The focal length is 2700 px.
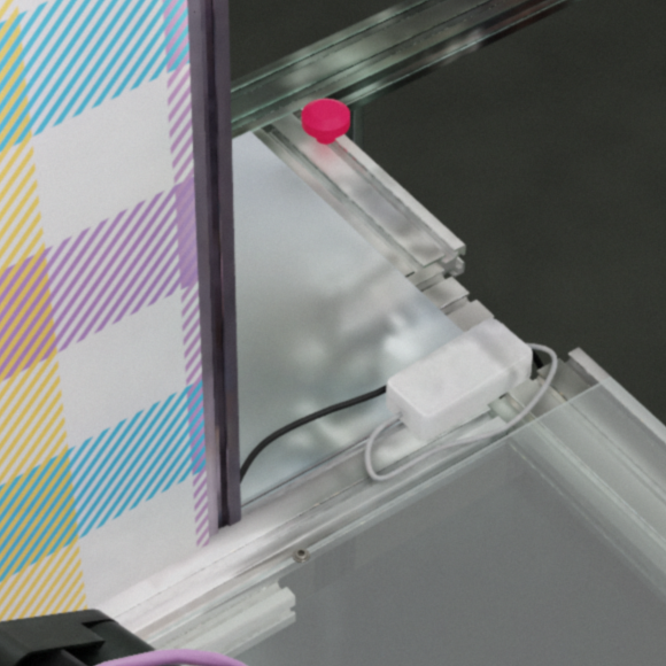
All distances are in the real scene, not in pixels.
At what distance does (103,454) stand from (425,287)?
39.9cm

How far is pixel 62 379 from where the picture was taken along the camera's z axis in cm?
163.2

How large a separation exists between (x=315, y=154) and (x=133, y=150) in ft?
1.89

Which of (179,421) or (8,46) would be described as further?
(179,421)

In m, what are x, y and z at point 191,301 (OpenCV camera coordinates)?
(-0.087, -0.019, 1.663)

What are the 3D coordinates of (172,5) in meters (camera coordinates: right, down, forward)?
(-0.088, -0.181, 1.491)

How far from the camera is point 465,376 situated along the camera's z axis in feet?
6.25

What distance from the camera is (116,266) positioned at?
159.9 centimetres

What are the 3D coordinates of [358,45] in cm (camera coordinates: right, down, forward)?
(2.1, -23.5, 220.2)

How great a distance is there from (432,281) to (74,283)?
496mm

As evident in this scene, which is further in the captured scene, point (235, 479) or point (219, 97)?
point (235, 479)

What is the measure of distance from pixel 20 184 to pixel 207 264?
18.6 centimetres

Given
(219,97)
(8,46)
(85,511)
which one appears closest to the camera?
(8,46)

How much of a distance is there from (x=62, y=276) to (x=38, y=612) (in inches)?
11.38

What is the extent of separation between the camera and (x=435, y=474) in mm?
1910

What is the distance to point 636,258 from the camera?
3114 mm

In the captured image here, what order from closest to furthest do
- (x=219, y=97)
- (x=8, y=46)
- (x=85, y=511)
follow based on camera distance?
(x=8, y=46), (x=219, y=97), (x=85, y=511)

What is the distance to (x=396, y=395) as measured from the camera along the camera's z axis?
6.223 feet

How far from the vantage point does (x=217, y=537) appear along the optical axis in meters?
1.84

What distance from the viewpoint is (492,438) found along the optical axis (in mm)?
1913

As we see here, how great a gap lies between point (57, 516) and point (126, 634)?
43.9cm

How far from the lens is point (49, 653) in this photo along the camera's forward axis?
1.23 m

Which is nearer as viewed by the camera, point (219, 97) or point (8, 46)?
point (8, 46)
